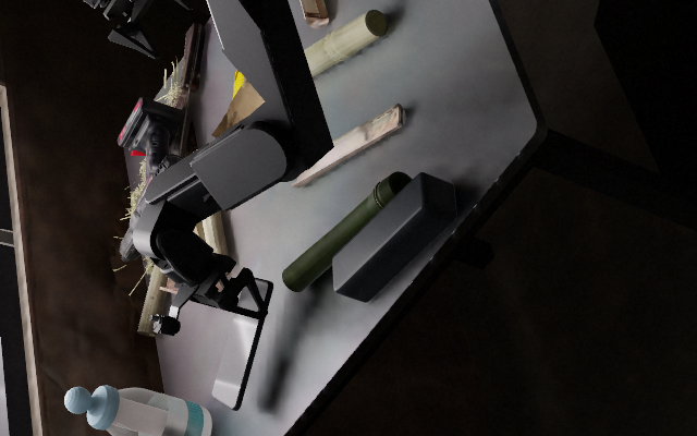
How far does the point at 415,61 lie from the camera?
2.802 m

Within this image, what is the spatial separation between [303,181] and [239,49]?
1.430 ft

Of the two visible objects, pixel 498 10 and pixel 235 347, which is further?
pixel 235 347

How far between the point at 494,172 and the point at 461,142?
0.104 meters

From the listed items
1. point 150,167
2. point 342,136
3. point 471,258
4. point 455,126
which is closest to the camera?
point 455,126

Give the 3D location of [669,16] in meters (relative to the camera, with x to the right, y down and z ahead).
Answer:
(0.501, -0.314, 3.177)

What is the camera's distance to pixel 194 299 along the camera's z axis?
2878 mm

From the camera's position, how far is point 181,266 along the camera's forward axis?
2775 millimetres

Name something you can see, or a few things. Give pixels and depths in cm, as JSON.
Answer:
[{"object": "pale bamboo tube", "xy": [351, 34], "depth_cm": 289.9}, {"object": "dark rectangular block", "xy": [366, 259], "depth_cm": 264.5}, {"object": "dark phone", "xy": [229, 397], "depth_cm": 284.9}, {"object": "long dark brown strip", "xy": [198, 35], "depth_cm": 337.2}]

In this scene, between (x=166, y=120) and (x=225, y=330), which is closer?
(x=225, y=330)

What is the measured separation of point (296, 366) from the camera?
9.256 ft

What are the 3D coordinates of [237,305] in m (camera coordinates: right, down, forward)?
(-0.158, 0.125, 2.906)

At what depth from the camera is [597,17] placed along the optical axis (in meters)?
3.338

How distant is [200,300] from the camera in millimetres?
2831

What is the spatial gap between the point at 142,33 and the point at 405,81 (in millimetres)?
502

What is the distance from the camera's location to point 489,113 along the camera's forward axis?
260.6cm

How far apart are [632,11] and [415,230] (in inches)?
32.84

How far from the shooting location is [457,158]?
2.637 metres
